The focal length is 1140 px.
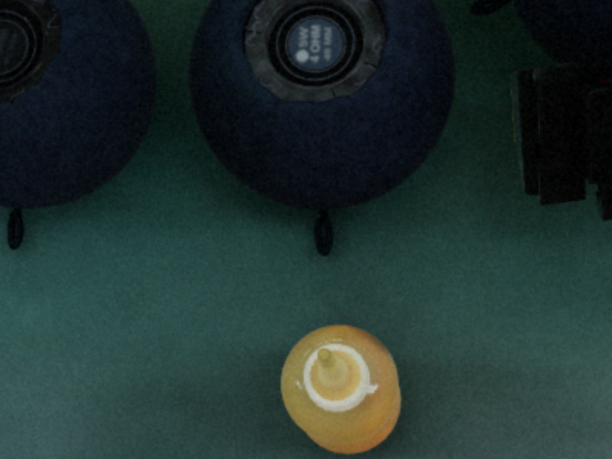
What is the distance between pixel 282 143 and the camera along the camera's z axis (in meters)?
0.52

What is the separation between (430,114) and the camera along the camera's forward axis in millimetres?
530

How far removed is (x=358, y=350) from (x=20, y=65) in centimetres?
20.8

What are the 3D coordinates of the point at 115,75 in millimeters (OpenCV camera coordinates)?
(-89, -72, 539)

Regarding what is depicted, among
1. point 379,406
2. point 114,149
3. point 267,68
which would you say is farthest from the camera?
point 114,149

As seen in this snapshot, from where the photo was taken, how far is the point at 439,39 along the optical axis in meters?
0.53

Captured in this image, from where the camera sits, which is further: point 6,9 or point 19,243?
point 19,243

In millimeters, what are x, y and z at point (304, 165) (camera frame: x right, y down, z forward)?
(-1, -29, 521)

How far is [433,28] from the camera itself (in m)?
0.53

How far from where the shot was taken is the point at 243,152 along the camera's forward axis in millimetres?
530

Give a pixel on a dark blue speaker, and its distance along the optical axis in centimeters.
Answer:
(278, 46), 52.7 centimeters

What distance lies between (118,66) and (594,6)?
21.8cm

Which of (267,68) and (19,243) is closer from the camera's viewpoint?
(267,68)

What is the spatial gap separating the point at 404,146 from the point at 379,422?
12.7 cm

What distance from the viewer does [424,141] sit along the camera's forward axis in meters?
0.54

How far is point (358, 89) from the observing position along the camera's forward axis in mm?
508

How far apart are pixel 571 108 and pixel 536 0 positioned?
0.195 ft

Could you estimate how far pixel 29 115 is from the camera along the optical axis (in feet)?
1.71
